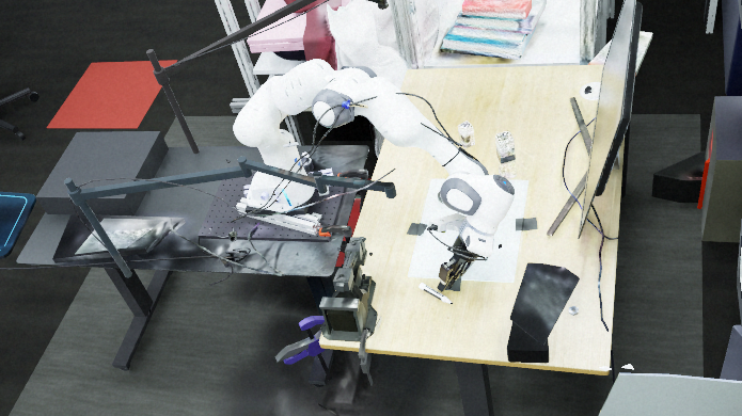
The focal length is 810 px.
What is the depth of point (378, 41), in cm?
300.7
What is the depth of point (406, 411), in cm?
290.3
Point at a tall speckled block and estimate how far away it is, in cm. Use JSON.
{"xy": [509, 163], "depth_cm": 242.7}
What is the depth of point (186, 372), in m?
3.240
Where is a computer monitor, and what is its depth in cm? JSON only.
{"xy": [617, 83], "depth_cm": 207.0}
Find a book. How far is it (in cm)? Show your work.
Position in the image: (487, 35)
Edges: (450, 30), (524, 38)
Span in pixels = √((524 - 450)² + (38 - 30)²) = 74 px
True span ≈ 27.9 cm
Distance from the camera = focal length × true span / span in pixels = 810 × 27.9 / 74 = 305.4 cm
